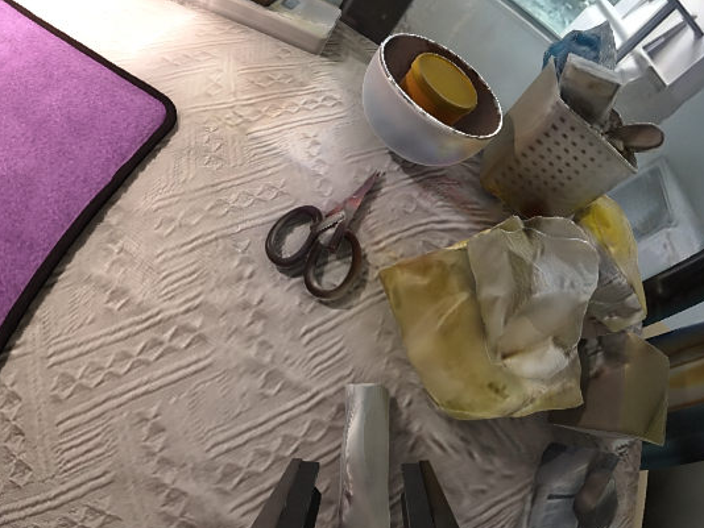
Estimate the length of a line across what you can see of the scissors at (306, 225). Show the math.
True span: about 5.2 cm
Edges: (277, 219), (355, 236)
Span in pixels = sqrt((355 - 277)^2 + (236 - 219)^2) = 80 px
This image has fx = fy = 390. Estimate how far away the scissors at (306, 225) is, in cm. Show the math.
Distance from the camera = focal length * true span / span in pixels = 390 * 5.2 / 80 = 25.4 cm
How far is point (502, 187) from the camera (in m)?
0.329
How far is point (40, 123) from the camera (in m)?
0.181
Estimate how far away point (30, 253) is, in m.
0.149
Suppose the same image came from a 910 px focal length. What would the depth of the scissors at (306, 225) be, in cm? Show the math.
Distance from the camera = focal length * true span / span in pixels = 910 * 5.2 / 80 = 59.1 cm
